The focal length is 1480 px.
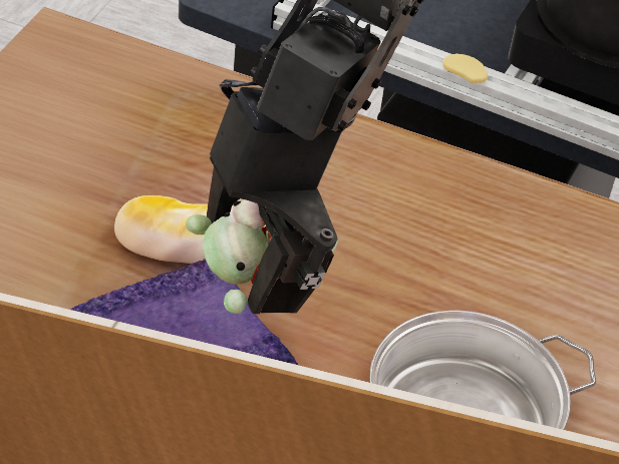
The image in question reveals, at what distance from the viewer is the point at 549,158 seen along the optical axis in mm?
1238

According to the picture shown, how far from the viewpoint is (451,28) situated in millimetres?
1077

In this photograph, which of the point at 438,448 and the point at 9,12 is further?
the point at 9,12

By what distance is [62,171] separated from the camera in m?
0.868

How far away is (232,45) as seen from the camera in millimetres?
2108

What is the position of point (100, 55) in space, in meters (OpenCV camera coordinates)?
(-0.135, -0.114, 0.948)

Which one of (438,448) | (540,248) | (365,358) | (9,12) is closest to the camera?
(438,448)

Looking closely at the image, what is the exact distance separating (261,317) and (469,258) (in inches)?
5.10

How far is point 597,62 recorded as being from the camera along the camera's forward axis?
0.983 m

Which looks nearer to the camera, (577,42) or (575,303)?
(575,303)

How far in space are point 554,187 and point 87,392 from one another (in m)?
0.379

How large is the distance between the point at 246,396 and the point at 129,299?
22.1 cm

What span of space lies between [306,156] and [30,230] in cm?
24.0

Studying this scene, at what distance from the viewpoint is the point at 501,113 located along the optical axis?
101.0 centimetres

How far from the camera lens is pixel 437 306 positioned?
819 mm

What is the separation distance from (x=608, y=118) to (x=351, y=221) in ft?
0.743

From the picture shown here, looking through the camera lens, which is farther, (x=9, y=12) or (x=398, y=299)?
(x=9, y=12)

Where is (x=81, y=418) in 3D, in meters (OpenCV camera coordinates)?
(-0.098, 0.081, 0.634)

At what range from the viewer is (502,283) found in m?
0.836

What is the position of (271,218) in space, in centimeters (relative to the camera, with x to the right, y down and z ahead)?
(-1.8, -0.6, 68.0)

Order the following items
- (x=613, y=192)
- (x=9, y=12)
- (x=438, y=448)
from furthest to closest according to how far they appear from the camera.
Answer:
1. (x=9, y=12)
2. (x=613, y=192)
3. (x=438, y=448)

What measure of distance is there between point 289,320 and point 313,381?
0.250 m

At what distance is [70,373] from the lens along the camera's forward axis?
615mm
